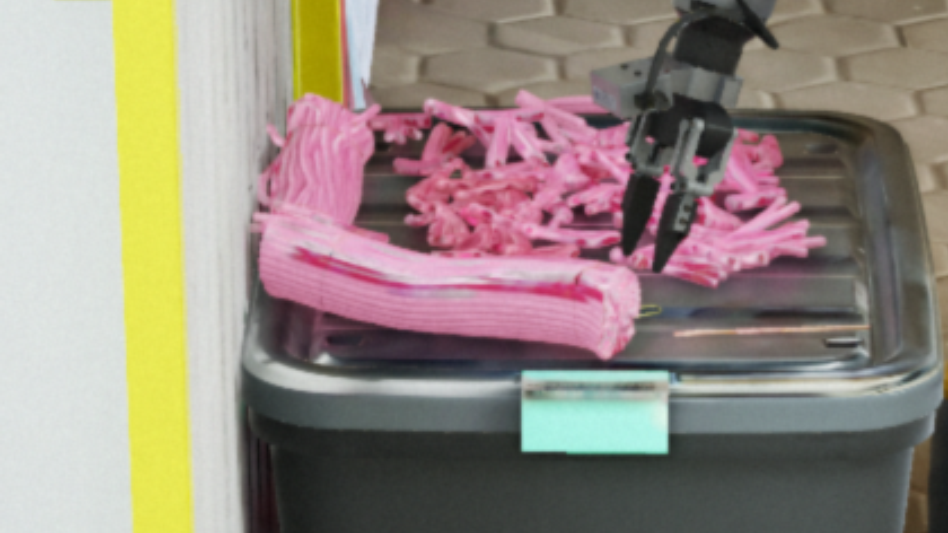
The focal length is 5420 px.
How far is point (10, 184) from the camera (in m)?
3.308
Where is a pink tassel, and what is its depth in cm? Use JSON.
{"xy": [441, 147], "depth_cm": 435.4}
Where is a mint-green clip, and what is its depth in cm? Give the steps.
Location: (642, 414)
Endpoints: (521, 411), (667, 411)
Apparent size = 667 - 521 = 146 px
Physical size: about 10.3 cm
Depth = focal length * physical size / apparent size = 5420 * 10.3 / 146 = 382.4 cm
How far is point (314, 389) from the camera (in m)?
3.852
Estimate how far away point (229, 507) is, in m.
3.811
